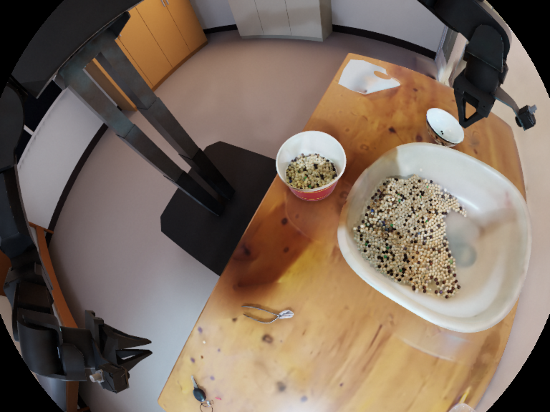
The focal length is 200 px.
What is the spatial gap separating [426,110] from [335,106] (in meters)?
0.268

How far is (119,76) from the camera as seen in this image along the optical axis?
29.5 cm

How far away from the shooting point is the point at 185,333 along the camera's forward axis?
3.216ft

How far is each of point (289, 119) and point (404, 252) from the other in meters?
1.337

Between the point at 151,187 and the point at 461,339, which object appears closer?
the point at 461,339

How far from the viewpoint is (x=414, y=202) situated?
304 millimetres

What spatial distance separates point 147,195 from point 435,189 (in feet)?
5.686

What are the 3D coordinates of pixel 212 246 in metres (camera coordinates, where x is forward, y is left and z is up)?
(0.880, 0.284, -0.183)

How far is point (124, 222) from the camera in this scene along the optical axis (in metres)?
1.370

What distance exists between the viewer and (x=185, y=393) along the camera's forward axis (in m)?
0.270

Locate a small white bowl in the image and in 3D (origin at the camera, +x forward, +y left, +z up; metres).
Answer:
(435, 119), at (0.373, -0.411, 0.221)

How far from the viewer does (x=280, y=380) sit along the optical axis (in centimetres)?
26.5

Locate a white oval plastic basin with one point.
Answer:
(432, 276)

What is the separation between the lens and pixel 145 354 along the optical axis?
0.203m

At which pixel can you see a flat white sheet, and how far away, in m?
(362,79), 0.477 m

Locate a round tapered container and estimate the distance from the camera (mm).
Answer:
(293,166), 384 mm

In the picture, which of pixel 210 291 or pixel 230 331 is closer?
pixel 230 331

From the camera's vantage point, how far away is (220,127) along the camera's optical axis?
150.4 centimetres

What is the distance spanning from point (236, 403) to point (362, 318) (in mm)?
291

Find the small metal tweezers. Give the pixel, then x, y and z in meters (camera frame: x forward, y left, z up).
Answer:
(286, 315), at (0.306, -0.020, -0.182)

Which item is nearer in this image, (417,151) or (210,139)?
(417,151)

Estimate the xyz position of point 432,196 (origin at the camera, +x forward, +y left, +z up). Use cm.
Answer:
(29.9, -29.4, 1.8)
